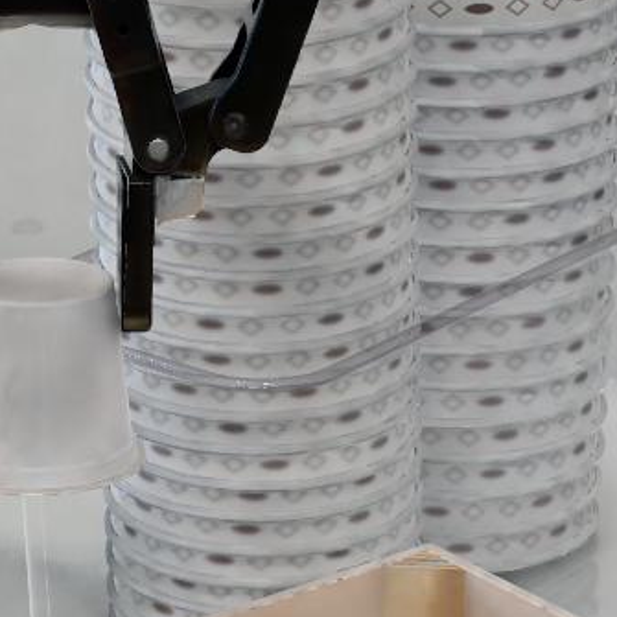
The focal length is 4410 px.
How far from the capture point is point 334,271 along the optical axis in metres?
1.152

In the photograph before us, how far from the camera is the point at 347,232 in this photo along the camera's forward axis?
1.150 metres

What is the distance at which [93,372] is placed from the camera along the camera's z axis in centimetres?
100.9

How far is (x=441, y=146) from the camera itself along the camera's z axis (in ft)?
4.005

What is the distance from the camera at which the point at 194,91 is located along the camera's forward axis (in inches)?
39.80

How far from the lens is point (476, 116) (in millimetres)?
1217

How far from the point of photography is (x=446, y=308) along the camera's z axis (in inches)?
48.60

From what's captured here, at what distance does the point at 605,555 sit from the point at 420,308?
102 millimetres

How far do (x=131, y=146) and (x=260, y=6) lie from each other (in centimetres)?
4.3

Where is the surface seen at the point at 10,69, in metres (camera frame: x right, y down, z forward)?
(-0.099, -0.080, 1.470)

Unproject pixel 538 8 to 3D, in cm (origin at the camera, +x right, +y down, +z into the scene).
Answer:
(6.3, -8.2, 121.2)

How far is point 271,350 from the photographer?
1155 mm

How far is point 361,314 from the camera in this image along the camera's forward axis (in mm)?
1165

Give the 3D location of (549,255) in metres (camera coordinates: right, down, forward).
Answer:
(0.068, -0.015, 1.237)
